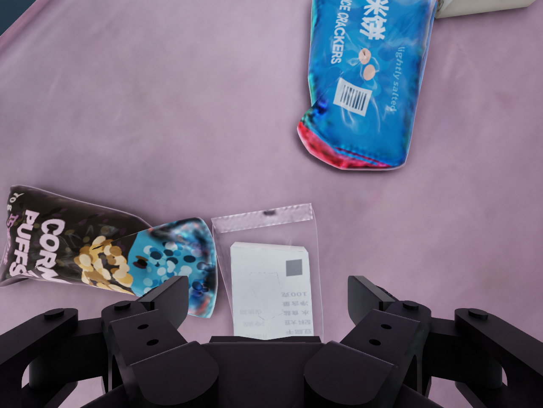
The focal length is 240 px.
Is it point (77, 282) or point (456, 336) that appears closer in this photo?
point (456, 336)

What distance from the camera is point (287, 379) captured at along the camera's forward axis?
5.1 centimetres

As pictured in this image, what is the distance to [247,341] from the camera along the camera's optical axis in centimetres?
6.6

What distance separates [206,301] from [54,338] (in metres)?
0.155

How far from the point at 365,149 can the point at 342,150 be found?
2.0cm

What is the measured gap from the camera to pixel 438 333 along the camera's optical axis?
76 mm

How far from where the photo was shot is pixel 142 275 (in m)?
0.201

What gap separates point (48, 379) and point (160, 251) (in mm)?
131

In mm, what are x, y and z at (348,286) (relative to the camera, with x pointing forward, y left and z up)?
(127, -41, -44)

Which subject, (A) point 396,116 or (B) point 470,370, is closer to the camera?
(B) point 470,370

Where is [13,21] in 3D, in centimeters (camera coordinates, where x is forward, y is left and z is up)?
(35.2, 37.9, 26.8)

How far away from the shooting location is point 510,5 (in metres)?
0.228

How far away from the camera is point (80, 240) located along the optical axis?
0.650ft

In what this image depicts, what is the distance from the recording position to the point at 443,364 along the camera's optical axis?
0.248 ft

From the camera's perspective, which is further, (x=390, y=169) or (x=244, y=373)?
(x=390, y=169)

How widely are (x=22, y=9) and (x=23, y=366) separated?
530 mm

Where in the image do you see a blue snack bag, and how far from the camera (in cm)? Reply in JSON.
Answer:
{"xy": [389, 47], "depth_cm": 19.9}

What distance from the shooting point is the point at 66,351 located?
7.4cm
